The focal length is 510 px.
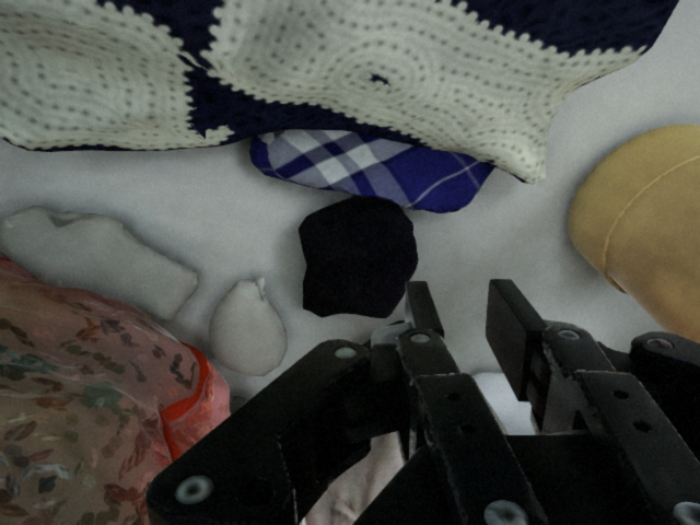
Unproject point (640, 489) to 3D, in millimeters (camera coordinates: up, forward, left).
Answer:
(-33, 73, -42)

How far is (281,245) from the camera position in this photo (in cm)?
30.4

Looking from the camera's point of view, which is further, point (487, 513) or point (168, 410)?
point (168, 410)

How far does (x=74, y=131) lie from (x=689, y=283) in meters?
0.263

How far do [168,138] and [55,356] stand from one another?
0.109m

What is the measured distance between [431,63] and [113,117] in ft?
0.396

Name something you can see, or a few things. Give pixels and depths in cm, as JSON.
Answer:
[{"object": "small grey cloth", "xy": [41, 248], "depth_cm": 25.8}]

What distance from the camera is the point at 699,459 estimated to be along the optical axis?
11.4 centimetres

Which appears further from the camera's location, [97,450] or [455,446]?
[97,450]

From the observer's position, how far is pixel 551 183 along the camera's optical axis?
30.1 cm

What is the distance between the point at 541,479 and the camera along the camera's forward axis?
83mm

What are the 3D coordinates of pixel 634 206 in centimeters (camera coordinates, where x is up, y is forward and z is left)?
(2.9, 26.0, -14.5)

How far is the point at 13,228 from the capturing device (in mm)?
257

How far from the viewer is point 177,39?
15.8 cm

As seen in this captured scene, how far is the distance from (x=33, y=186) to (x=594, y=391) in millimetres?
277

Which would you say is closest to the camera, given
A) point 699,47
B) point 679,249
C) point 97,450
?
point 97,450

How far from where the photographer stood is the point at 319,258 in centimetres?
27.0

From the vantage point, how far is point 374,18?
169 mm
